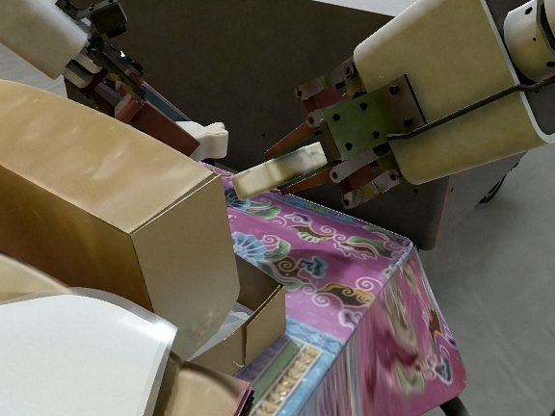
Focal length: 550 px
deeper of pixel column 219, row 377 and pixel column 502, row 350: pixel column 502, row 350
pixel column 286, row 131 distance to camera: 53 centimetres
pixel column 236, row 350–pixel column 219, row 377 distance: 15 centimetres
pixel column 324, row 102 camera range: 35 centimetres
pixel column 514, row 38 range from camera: 23 centimetres
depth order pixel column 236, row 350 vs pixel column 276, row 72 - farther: pixel column 276, row 72
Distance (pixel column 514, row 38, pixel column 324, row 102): 14 centimetres
